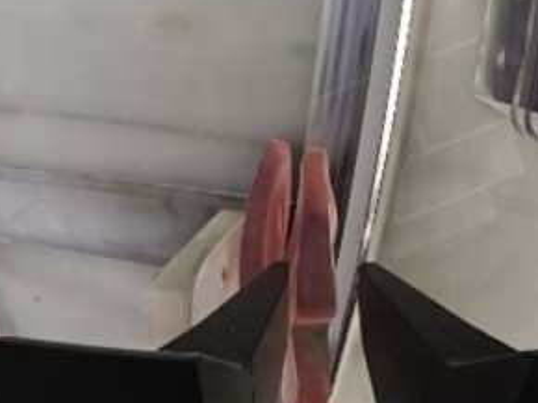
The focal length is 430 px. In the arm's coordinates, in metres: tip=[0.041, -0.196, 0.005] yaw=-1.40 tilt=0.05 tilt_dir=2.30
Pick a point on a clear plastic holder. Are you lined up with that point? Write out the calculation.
Clear plastic holder: pixel (69, 210)
Spot straight below the gripper: (322, 212)
Error right in the picture ≈ -0.103 m
Error up in the picture ≈ -0.002 m
Picture right, in the arm's axes = (cos(yaw), sin(yaw)) = (cos(-1.40), sin(-1.40)) = (0.170, -0.985)
Picture up, in the arm's axes = (-sin(yaw), cos(yaw)) = (0.985, 0.170)
Move = error right * picture right + error up * picture up = -0.103 * (0.170, -0.985) + (-0.002) * (0.985, 0.170) = (-0.019, 0.101) m
Goal = tip + move = (0.041, -0.196) + (-0.019, 0.101) = (0.022, -0.095) m
Distance to move = sqrt((-0.019)^2 + 0.101^2) = 0.103 m
Lined up (within 0.02 m)? 0.103 >= 0.02, so no
